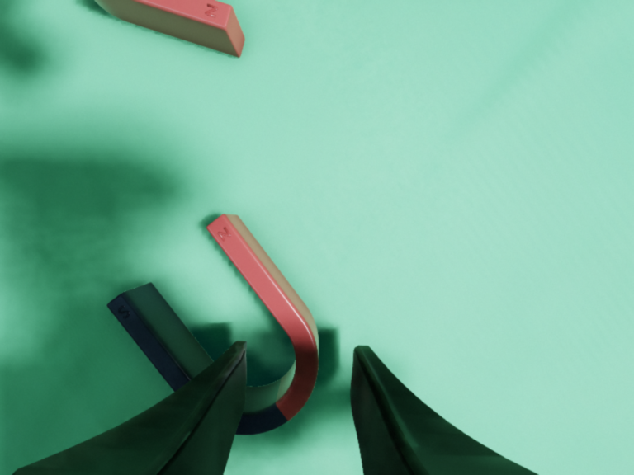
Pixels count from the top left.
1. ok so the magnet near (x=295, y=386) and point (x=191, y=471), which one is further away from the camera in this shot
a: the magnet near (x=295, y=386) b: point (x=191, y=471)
a: the magnet near (x=295, y=386)
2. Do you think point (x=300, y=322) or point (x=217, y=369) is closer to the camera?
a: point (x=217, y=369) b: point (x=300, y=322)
a: point (x=217, y=369)
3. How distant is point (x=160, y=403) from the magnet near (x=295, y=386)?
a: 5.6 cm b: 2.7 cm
a: 5.6 cm
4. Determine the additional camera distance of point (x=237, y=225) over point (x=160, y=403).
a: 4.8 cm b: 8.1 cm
a: 4.8 cm
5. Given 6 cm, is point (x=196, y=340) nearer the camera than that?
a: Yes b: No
b: No
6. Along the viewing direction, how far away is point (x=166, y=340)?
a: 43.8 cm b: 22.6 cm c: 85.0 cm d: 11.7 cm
d: 11.7 cm
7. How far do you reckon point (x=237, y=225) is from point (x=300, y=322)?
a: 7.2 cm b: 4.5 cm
b: 4.5 cm
